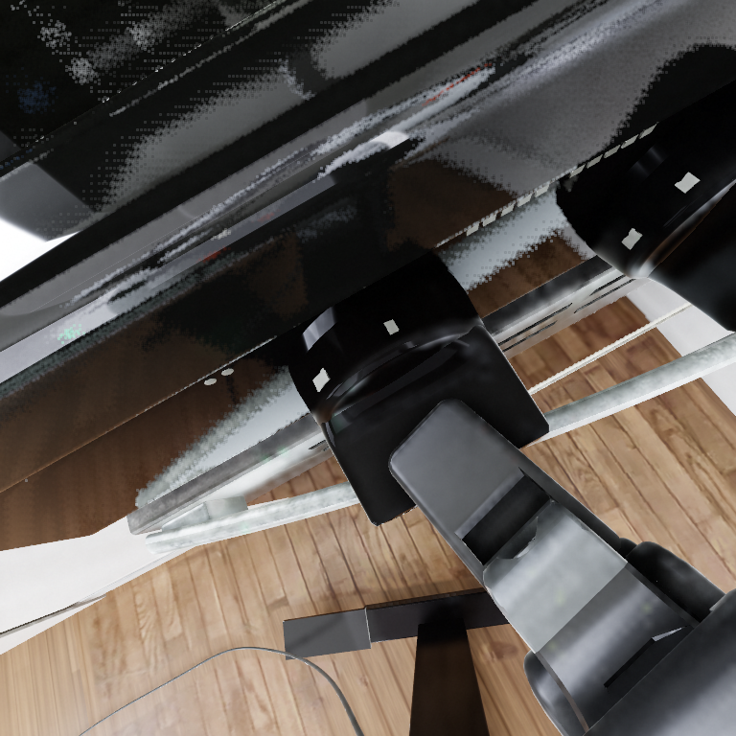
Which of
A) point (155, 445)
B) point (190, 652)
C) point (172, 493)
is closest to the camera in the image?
point (155, 445)

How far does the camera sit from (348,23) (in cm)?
3.5

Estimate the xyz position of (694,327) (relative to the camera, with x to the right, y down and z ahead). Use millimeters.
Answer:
(744, -93, 778)

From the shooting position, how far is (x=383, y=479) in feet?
0.262

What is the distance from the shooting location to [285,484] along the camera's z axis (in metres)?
0.229

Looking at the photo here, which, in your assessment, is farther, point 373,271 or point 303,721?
point 303,721

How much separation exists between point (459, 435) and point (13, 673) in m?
1.522

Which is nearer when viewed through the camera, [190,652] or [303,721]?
[303,721]

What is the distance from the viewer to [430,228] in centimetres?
4.7

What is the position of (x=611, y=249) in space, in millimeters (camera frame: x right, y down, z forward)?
(69, -33, 96)

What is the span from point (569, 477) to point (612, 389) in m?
0.828

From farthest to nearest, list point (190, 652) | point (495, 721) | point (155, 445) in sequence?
point (190, 652) → point (495, 721) → point (155, 445)

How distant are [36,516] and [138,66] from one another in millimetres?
123

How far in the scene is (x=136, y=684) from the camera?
0.856 metres

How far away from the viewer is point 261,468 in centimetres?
14.8

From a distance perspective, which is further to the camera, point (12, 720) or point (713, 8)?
point (12, 720)

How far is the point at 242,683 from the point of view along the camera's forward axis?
0.816 m

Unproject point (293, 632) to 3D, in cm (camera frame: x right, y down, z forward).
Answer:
(-16.9, 60.3, 77.6)

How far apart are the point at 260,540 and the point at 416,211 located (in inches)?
40.27

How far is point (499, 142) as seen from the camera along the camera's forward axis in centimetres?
4.0

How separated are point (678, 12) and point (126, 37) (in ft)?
0.414

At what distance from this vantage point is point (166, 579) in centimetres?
91.6

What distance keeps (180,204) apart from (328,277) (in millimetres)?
18
